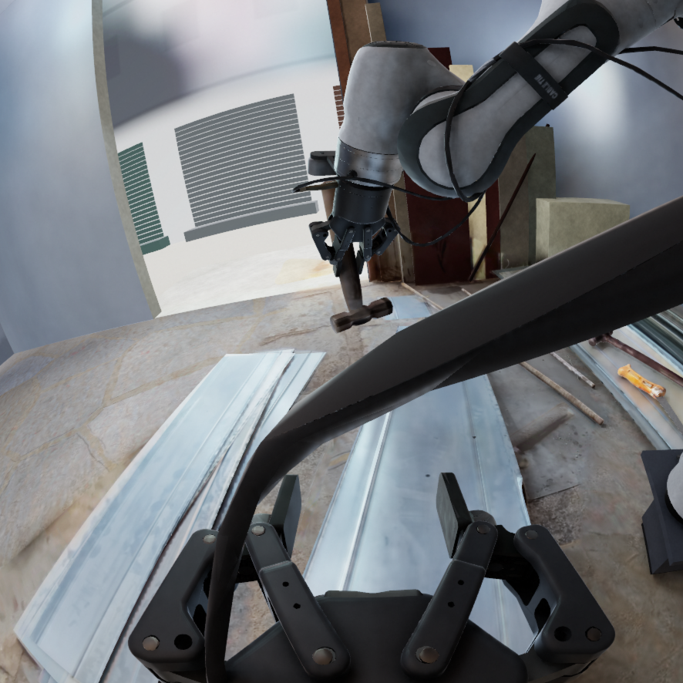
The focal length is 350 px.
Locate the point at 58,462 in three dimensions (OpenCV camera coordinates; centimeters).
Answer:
(-102.4, 42.4, 92.0)

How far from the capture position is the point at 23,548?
587mm

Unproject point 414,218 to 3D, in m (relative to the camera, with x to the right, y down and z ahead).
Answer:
(0.347, -0.596, 1.596)

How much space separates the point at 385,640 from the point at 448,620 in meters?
0.018

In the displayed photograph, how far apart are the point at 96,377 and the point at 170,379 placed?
0.562 metres

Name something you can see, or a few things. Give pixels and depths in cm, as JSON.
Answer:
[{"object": "long thin brown rod", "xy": [577, 403], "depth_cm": 78.5}, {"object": "club hammer", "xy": [357, 319], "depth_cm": 55.1}, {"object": "long metal panel", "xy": [223, 476], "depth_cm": 79.5}]

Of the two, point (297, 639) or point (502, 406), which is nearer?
point (297, 639)

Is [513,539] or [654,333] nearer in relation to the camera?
[513,539]

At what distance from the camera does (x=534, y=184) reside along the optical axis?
144.7 centimetres

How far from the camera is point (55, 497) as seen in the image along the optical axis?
773 mm

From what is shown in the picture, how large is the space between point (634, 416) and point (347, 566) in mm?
764

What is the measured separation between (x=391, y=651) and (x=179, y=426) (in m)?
1.095

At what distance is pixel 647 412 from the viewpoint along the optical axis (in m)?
0.604

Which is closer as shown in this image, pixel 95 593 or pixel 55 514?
pixel 95 593

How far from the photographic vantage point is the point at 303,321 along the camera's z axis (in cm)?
158.0

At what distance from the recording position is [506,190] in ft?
4.834

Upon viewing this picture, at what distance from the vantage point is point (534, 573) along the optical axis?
0.102 meters

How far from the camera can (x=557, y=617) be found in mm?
64
